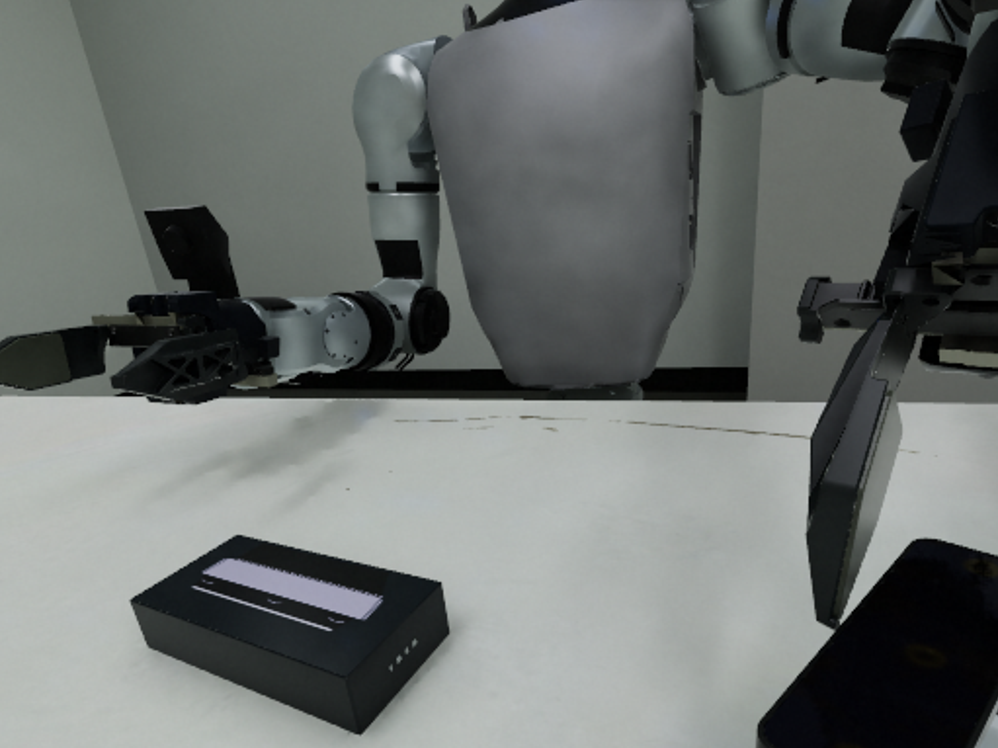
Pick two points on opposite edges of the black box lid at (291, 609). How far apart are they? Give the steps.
Physical span ≈ 5.8 cm
Edge pixels: (257, 693), (315, 552)
Apparent span = √((315 - 257)² + (693 - 552)²) = 152 px
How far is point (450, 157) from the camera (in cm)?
50.1
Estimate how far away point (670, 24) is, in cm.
41.8
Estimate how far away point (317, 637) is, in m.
0.203
